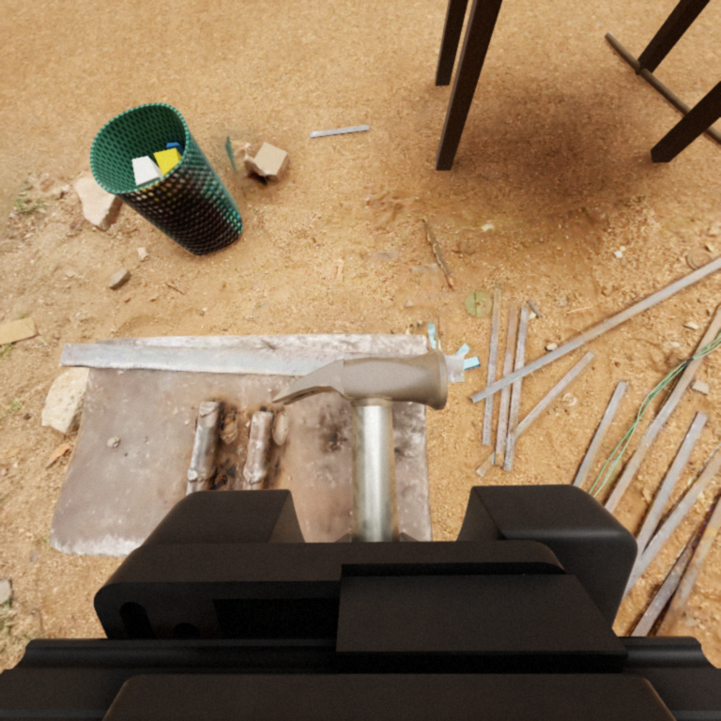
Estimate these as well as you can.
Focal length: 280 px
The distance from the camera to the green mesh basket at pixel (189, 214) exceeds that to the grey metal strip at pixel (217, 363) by 15.4 inches.
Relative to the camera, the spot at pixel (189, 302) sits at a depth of 27.7 inches.
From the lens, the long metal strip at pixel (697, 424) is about 22.5 inches away.
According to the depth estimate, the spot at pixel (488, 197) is 28.3 inches from the camera.
